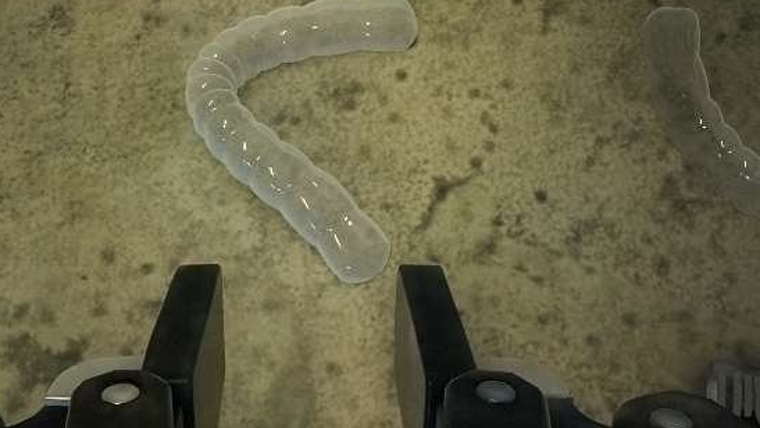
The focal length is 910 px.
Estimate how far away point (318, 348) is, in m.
0.203
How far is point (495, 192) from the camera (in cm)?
21.8
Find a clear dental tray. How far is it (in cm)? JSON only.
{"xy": [213, 120], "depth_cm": 21.0}
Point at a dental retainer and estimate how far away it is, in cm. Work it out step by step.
Location: (677, 85)
Opposite edges: (653, 11), (741, 211)
Apparent span = sqrt((741 - 653)^2 + (211 - 11)^2) = 219 px
True span: about 5.5 cm
Depth = focal length * true span / apparent span = 910 * 5.5 / 219 = 22.9 cm
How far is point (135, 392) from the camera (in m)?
0.105
